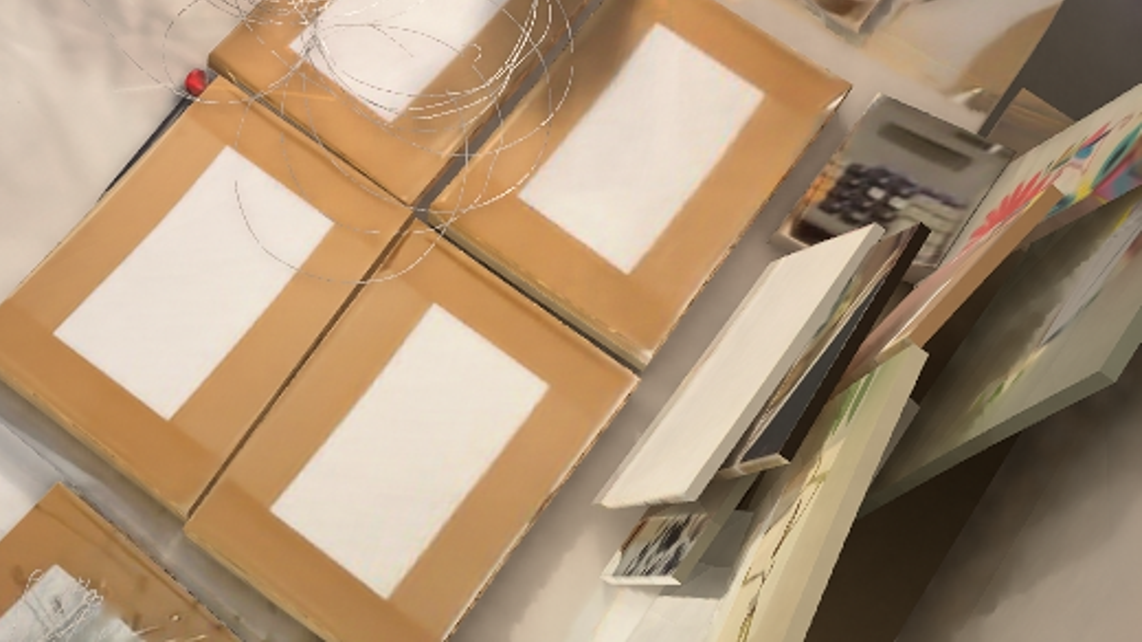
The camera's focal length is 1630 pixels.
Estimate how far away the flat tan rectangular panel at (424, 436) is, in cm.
141.1
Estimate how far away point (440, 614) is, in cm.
132.8
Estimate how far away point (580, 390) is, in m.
1.415
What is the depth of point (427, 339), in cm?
142.4
